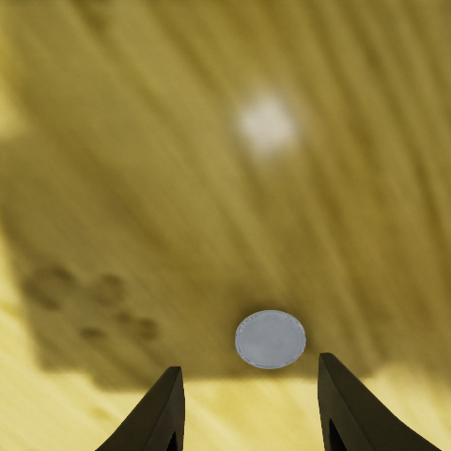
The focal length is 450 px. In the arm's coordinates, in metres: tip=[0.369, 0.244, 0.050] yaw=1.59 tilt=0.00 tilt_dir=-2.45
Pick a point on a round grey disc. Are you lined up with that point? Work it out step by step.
Round grey disc: at (275, 344)
Where the gripper would land: (249, 342)
Error right in the image: about 0.007 m
Error up in the image: about -0.001 m
Image right, in the arm's axes = (cos(yaw), sin(yaw)) = (cos(1.59), sin(1.59)) = (-0.019, 1.000)
Image up, in the arm's axes = (-sin(yaw), cos(yaw)) = (-1.000, -0.019)
Move = error right * image right + error up * image up = 0.007 * (-0.019, 1.000) + (-0.001) * (-1.000, -0.019) = (0.001, 0.007) m
Target = tip + move = (0.369, 0.244) + (0.001, 0.007) = (0.370, 0.251) m
Length of the move = sqrt(0.001^2 + 0.007^2) = 0.007 m
Lined up (within 0.02 m)? 0.007 < 0.02, so yes
